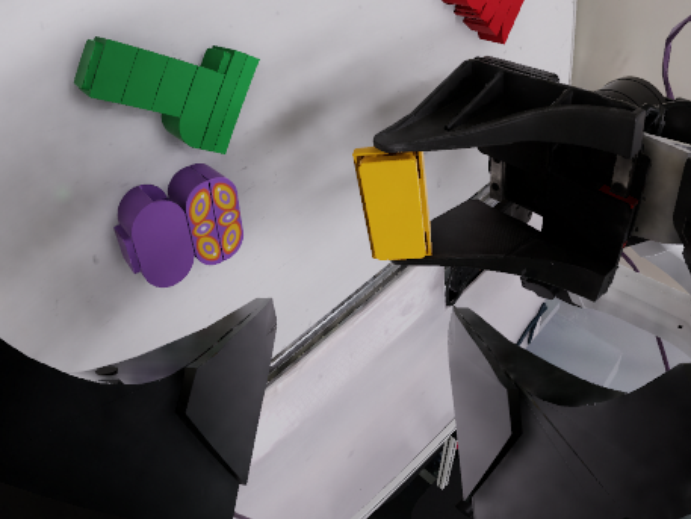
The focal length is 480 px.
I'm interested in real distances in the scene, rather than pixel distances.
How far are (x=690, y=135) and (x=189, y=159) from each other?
12.61 inches

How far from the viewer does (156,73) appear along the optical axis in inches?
9.30

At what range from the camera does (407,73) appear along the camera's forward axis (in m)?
0.410

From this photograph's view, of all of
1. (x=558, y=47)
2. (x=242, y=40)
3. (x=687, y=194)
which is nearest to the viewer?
(x=687, y=194)

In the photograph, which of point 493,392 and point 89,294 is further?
point 89,294

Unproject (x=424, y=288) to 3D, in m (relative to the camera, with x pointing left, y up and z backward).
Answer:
(-0.099, -0.036, -0.597)

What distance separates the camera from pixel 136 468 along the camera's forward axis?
0.064 meters

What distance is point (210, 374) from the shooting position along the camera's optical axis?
3.62 inches

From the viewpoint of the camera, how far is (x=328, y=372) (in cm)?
53.6

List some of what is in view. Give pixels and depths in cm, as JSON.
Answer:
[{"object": "yellow toy brick", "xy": [405, 208], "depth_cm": 22.7}, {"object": "green toy brick", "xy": [147, 74], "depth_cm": 23.3}, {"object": "oval purple toy brick", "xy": [150, 245], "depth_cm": 28.4}]

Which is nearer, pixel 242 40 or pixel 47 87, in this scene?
pixel 47 87

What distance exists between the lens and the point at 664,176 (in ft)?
0.636

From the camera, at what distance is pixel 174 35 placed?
10.28 inches

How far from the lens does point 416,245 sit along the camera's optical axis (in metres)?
0.241

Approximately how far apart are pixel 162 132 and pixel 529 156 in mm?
225

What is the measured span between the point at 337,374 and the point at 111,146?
0.375m

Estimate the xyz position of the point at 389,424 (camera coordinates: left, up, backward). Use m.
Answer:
(-0.067, -0.260, -0.720)

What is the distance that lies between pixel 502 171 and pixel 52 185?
0.898 feet
